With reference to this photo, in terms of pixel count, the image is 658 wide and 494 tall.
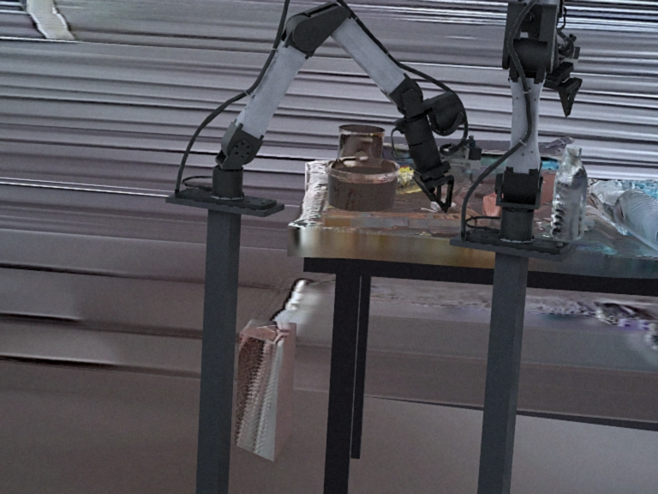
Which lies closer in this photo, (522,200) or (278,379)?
(522,200)

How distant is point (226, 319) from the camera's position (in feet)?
13.846

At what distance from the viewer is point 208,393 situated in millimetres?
4263

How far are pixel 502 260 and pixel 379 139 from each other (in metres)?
0.634

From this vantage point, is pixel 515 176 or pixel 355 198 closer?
pixel 515 176

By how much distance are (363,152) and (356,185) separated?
10.54 inches

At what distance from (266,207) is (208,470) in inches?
23.03

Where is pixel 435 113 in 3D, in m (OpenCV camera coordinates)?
(0.218, -0.273, 4.221)

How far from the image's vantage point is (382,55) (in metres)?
4.163

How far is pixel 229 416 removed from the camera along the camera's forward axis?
429.8 centimetres

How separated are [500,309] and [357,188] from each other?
440 mm

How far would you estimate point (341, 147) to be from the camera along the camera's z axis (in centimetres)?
448.8

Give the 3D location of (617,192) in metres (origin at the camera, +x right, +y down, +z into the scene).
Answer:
(0.592, -0.112, 4.236)

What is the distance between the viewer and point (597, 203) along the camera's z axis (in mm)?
4294

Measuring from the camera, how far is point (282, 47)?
4118 mm

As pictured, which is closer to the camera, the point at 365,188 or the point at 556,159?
the point at 365,188

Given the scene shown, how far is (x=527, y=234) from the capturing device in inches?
154.06

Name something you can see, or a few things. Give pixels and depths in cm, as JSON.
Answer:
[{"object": "plastic bottle", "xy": [574, 194], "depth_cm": 404.9}, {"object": "round open container", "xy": [346, 186], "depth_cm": 421.7}, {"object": "long orange-brown bar", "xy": [411, 220], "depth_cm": 409.4}]
